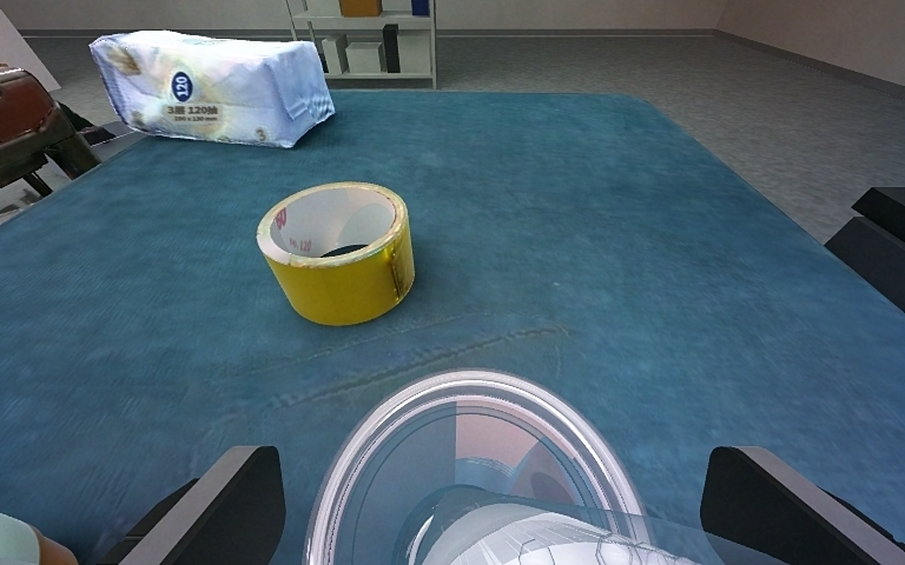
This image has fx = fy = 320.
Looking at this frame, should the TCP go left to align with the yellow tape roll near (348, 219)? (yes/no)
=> Yes.
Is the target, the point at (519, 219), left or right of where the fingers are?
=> Pretty sure it's right.
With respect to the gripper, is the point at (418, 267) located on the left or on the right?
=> I'd say left.
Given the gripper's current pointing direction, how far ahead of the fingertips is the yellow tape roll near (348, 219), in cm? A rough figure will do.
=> Roughly 19 cm ahead of the tips.
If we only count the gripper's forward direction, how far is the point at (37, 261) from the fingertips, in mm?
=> About 191 mm, forward only.
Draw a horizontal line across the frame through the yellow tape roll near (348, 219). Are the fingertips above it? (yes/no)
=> No.
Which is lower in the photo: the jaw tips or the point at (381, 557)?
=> In the photo, the point at (381, 557) appears lower than the jaw tips.
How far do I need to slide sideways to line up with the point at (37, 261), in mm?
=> Looks like 336 mm to the left.
